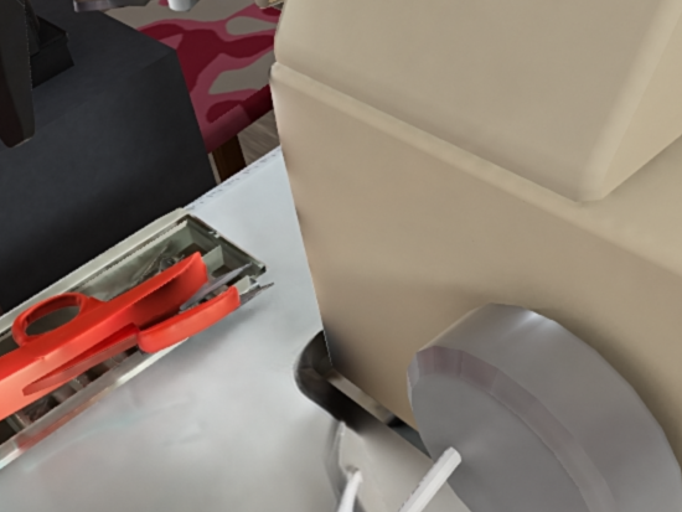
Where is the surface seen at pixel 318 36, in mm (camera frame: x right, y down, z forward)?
(-6, -55, 275)

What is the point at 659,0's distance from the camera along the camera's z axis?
20.8 cm

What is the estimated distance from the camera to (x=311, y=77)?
282mm

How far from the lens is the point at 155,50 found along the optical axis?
56.6cm

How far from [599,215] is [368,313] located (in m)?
0.11

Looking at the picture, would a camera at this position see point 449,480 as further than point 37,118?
No

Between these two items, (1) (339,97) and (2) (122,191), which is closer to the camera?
(1) (339,97)

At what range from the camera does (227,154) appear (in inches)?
59.04

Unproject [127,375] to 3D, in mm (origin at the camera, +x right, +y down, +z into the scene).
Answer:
(-75, 42, 382)

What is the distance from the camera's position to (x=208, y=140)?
1101 mm

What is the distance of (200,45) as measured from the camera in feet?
4.04

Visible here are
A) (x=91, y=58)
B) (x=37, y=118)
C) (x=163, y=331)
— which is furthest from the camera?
(x=91, y=58)

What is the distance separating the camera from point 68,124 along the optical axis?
1.764ft

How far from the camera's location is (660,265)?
0.704 feet

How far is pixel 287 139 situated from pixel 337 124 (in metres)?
0.03

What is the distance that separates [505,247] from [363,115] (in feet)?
0.16

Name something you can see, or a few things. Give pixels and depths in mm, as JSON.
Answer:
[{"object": "red thread snips", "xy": [72, 357], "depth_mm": 375}, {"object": "machine hand wheel", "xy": [533, 387], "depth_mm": 229}]

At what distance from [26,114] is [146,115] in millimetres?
286
